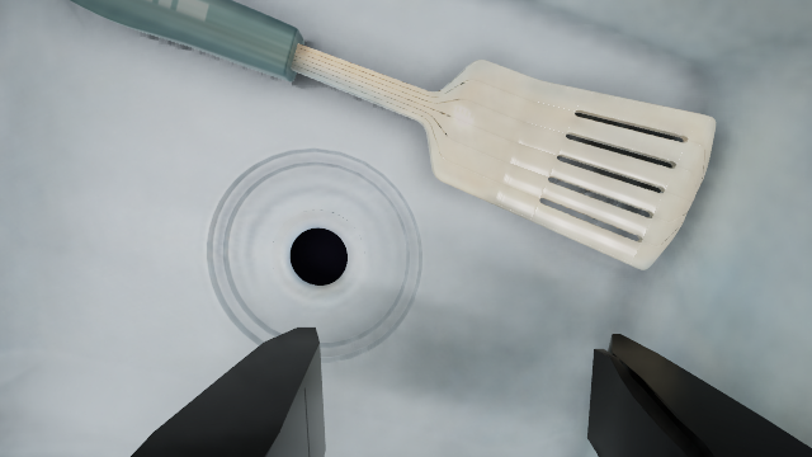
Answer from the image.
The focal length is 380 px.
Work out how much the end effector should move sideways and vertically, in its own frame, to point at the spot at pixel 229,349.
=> left: 6.6 centimetres, then down: 1.4 centimetres
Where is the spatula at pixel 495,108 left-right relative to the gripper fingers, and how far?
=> right: 1.5 centimetres
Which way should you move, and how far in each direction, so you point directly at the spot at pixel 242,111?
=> left: 5.7 centimetres, then up: 5.9 centimetres
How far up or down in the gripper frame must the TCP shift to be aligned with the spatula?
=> up: 5.9 centimetres
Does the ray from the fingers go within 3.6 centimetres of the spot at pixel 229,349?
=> no
